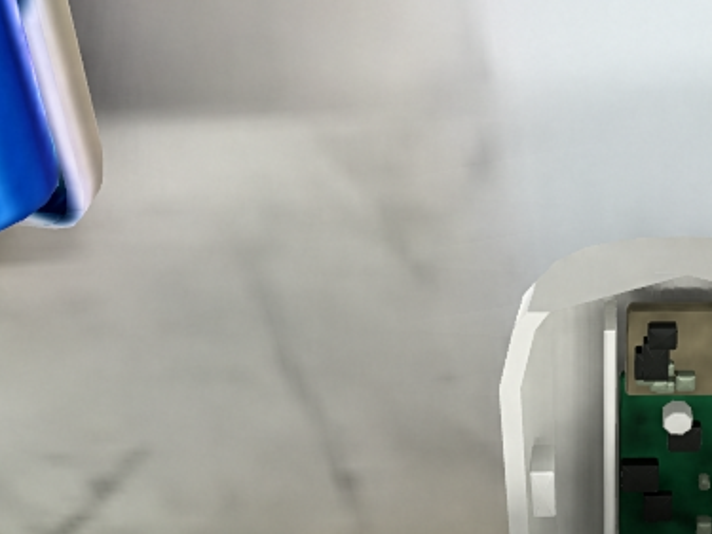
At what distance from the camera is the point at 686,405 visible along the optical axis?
0.086 meters

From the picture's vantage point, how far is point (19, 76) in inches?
4.07

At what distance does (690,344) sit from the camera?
82 mm

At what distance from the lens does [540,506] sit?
8.5 centimetres

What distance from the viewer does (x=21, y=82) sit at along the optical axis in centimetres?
10.4

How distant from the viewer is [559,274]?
7.8 centimetres

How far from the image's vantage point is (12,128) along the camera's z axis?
10.3 centimetres

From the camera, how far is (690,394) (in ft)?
0.278
